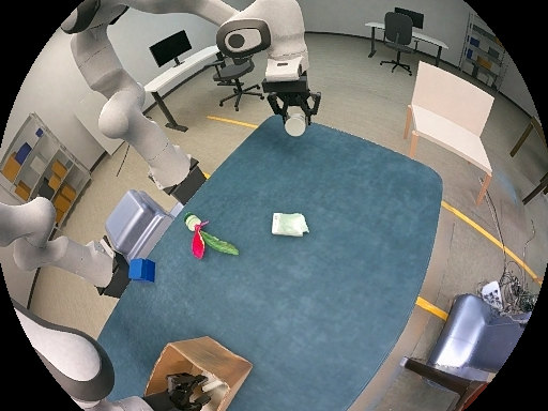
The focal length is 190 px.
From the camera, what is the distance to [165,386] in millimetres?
230

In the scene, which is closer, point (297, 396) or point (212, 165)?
point (297, 396)

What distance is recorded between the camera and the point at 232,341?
1.192 feet

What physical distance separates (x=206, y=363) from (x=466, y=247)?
1712mm

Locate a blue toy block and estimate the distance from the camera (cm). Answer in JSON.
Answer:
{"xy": [143, 274], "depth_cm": 43.8}

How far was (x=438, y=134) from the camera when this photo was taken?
919 mm

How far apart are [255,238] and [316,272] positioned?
176mm

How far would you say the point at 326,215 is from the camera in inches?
19.03

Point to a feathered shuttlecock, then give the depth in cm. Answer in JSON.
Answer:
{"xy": [191, 217], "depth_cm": 51.7}

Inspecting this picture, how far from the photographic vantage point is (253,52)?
29.4 centimetres

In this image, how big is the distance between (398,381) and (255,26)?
1639 millimetres

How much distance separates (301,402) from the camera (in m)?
0.26

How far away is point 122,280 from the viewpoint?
21.31 inches

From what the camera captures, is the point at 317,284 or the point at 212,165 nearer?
the point at 317,284

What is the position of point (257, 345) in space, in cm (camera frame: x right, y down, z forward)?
(-3.7, 31.4, 35.3)

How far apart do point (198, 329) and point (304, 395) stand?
0.986 ft

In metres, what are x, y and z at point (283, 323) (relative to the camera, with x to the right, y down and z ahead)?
(0.020, 0.262, 0.371)

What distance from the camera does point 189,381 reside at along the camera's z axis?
23.3cm

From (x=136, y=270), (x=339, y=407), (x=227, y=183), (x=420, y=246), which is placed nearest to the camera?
(x=339, y=407)
